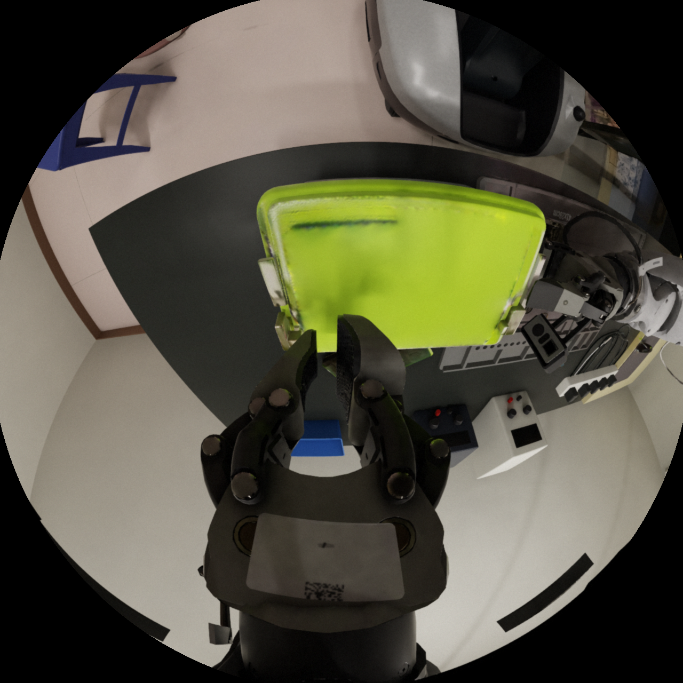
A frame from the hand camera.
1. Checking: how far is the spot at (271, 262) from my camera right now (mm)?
122
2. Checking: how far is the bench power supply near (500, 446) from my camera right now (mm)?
409
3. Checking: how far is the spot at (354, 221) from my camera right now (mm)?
107
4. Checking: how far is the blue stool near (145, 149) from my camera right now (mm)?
490
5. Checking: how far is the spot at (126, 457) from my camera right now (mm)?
612
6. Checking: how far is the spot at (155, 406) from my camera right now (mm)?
783
